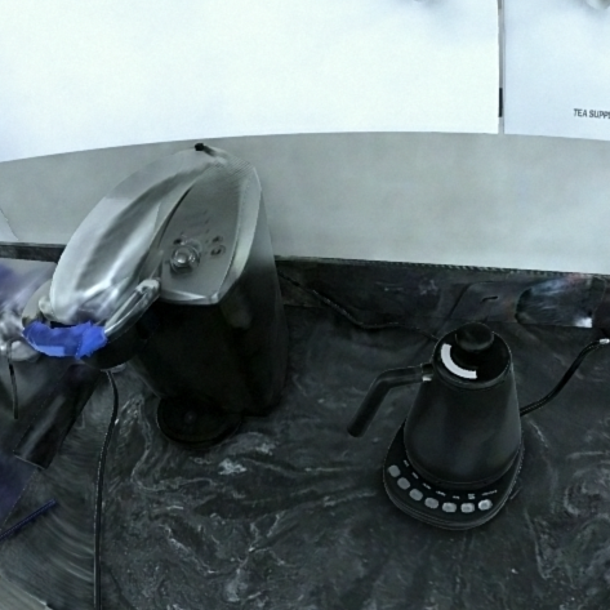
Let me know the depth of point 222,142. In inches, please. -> 26.2 inches
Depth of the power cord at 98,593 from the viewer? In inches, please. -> 19.2 inches
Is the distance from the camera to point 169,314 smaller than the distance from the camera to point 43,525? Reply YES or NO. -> YES
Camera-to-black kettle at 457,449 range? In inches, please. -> 18.5 inches
